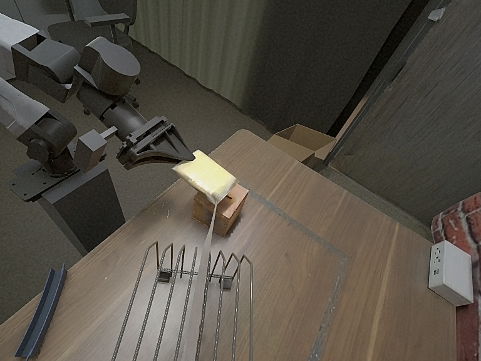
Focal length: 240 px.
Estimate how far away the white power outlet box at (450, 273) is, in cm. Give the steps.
True size ≈ 14.9 cm
Endpoints: (450, 242), (450, 302)
Size in pixels = 302 - 242 = 60 px
Distance from the camera = focal length * true size / size in pixels = 240 * 14.9 / 60 = 59.6 cm
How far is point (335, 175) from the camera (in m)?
2.069
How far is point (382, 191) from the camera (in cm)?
193.8
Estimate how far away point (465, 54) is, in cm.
124.0
